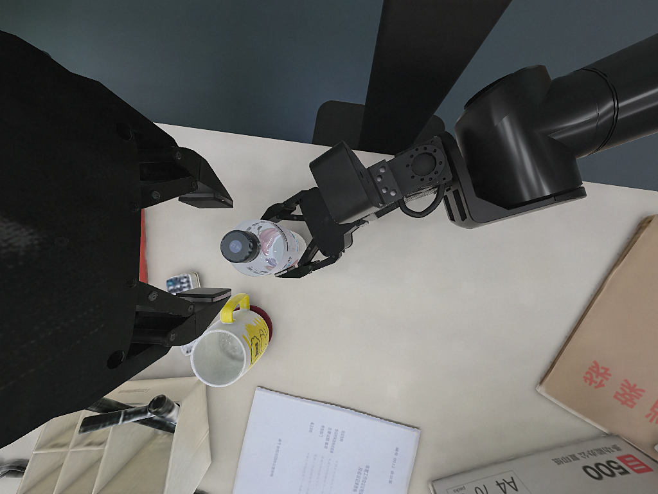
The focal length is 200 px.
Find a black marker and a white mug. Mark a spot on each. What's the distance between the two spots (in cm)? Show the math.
Black marker: pixel (167, 405), depth ≈ 29.4 cm
White mug: pixel (210, 359), depth ≈ 32.1 cm
Gap across the image ≈ 7.0 cm
Depth gap = 32.1 − 29.4 = 2.7 cm
Straight-line distance = √(gap across the image² + depth gap²) = √(7.0² + 2.7²) = 7.5 cm
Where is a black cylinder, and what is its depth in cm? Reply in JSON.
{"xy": [114, 419], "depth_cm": 28.8}
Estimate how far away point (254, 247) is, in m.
0.18
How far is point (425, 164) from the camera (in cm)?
18.7
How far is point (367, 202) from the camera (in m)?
0.12
